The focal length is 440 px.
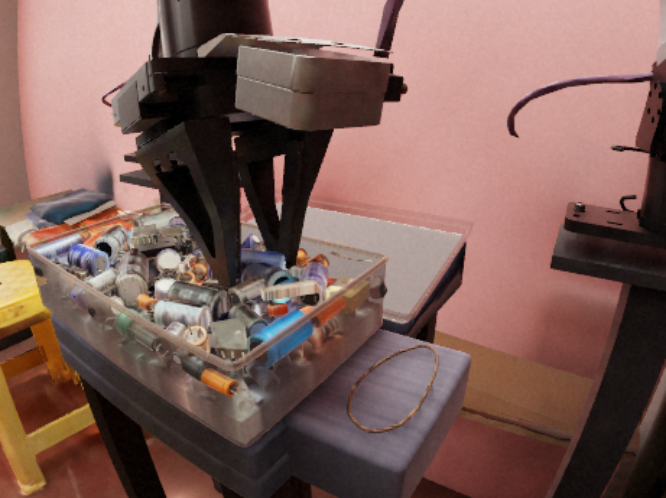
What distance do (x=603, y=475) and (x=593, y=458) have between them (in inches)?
1.23

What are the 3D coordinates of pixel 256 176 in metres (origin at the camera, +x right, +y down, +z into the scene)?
(-0.042, -0.039, 0.238)

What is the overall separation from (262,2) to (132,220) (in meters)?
0.191

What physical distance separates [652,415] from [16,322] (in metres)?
1.181

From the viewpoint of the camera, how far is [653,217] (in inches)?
11.71

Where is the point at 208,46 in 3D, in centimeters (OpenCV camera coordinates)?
(-5.0, -7.9, 15.8)

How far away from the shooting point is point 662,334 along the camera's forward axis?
0.321 m

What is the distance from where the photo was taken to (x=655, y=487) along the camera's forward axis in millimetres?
387

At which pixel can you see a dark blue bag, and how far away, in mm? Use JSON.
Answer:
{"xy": [42, 211], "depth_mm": 1319}

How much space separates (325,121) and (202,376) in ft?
0.320

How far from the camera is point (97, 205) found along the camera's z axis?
139.9cm

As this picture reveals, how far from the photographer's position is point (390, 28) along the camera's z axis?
0.157 meters

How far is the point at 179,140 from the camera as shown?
0.545 feet

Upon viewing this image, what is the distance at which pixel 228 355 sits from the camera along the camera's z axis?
153mm

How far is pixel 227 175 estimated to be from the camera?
179 millimetres

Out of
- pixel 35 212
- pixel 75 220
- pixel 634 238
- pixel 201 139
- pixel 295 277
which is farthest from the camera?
pixel 35 212

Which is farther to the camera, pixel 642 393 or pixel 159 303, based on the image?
pixel 642 393

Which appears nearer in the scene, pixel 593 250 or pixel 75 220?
pixel 593 250
